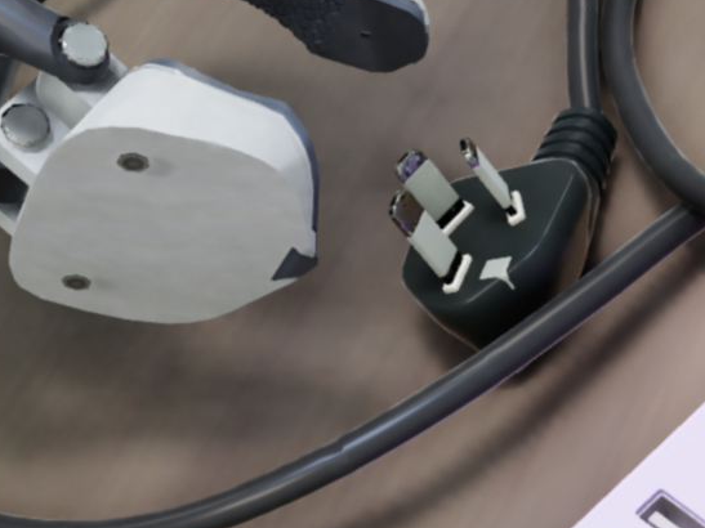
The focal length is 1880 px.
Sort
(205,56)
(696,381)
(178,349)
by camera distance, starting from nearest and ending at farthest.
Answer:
(696,381), (178,349), (205,56)

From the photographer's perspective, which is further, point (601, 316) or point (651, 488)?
point (601, 316)

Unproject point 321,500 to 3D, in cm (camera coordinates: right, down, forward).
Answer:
(-0.6, 4.2, 33.5)

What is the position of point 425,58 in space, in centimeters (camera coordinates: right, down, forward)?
(1.6, -4.4, 40.0)

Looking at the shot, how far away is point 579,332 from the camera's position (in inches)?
13.50

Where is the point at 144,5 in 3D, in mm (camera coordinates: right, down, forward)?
(-49, -60, 437)

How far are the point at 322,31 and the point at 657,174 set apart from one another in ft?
0.217

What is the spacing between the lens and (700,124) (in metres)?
0.367

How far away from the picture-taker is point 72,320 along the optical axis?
14.92 inches

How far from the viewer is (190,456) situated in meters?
0.349

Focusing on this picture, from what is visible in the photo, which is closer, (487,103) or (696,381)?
(696,381)

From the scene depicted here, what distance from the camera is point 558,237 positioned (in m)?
0.324

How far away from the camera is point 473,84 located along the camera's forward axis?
0.391m

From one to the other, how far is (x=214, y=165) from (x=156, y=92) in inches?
0.56

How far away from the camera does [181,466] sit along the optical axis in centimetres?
34.8

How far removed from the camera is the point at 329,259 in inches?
14.60

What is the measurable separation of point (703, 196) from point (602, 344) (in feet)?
0.108

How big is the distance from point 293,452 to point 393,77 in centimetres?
9.5

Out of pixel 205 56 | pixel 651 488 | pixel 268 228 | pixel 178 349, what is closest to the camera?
pixel 651 488

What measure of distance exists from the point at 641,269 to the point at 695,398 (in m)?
0.024

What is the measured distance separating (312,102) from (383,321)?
0.065 metres

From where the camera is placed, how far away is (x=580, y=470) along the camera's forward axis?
0.324m

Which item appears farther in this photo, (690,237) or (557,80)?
(557,80)
